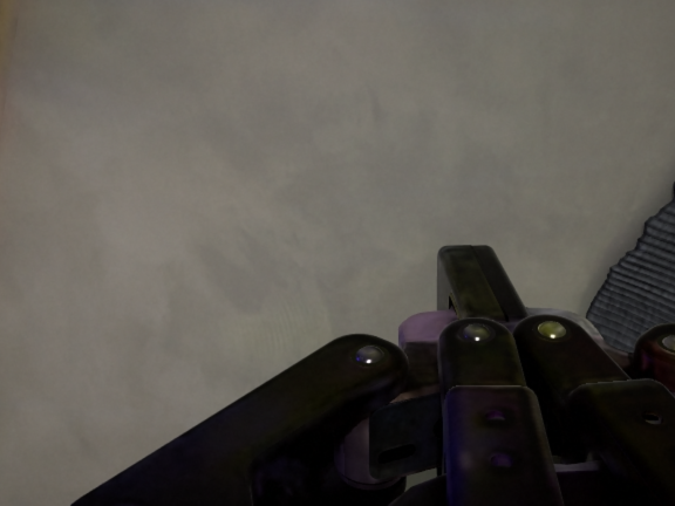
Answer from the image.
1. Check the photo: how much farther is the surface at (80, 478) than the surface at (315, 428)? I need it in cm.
Close to 17.7 cm.
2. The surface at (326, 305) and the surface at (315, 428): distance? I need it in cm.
I'd say 14.2 cm.
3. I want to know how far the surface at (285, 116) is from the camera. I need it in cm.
I'd say 22.5 cm.
